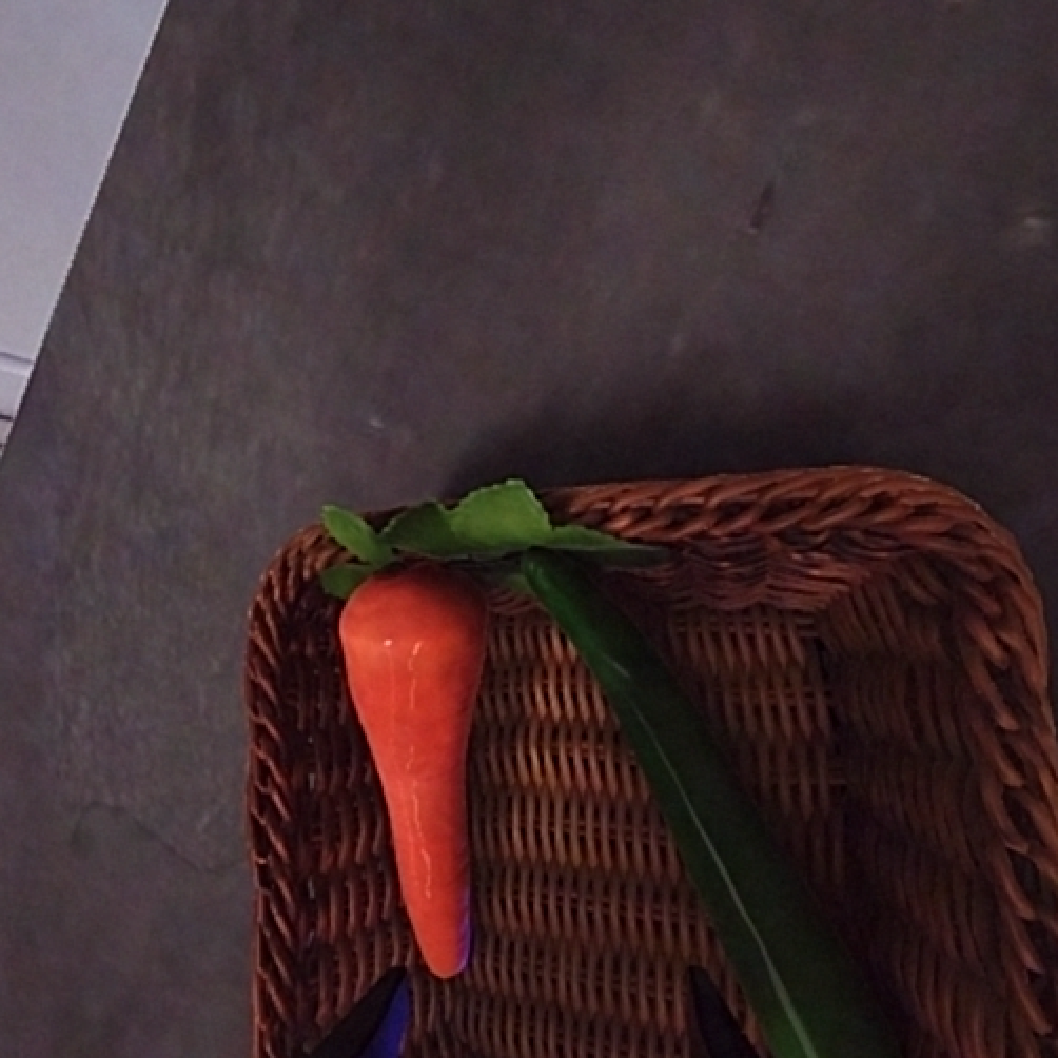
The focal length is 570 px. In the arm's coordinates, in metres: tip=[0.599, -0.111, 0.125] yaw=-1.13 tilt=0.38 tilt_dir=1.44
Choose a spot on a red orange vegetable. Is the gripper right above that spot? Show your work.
Red orange vegetable: pixel (386, 641)
Where the gripper would land: (632, 834)
Offset right in the picture ≈ -0.047 m
Offset up in the picture ≈ 0.064 m
Picture right, in the arm's axes = (cos(yaw), sin(yaw)) = (cos(-1.13), sin(-1.13)) = (0.427, -0.904)
Picture up, in the arm's axes = (-sin(yaw), cos(yaw)) = (0.904, 0.427)
Move = offset right * picture right + offset up * picture up = -0.047 * (0.427, -0.904) + 0.064 * (0.904, 0.427) = (0.038, 0.070) m
Goal = tip + move = (0.599, -0.111) + (0.038, 0.070) = (0.637, -0.041) m
Distance to move = sqrt(0.038^2 + 0.070^2) = 0.080 m
Lined up (within 0.02 m)? 0.080 >= 0.02, so no
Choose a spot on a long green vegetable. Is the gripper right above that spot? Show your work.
Long green vegetable: pixel (827, 1050)
Where the gripper would land: (632, 834)
Offset right in the picture ≈ 0.054 m
Offset up in the picture ≈ -0.024 m
Picture right, in the arm's axes = (cos(yaw), sin(yaw)) = (cos(-1.13), sin(-1.13)) = (0.427, -0.904)
Picture up, in the arm's axes = (-sin(yaw), cos(yaw)) = (0.904, 0.427)
Move = offset right * picture right + offset up * picture up = 0.054 * (0.427, -0.904) + (-0.024) * (0.904, 0.427) = (0.001, -0.059) m
Goal = tip + move = (0.599, -0.111) + (0.001, -0.059) = (0.600, -0.170) m
Distance to move = sqrt(0.001^2 + (-0.059)^2) = 0.059 m
Lined up (within 0.02 m)? 0.059 >= 0.02, so no
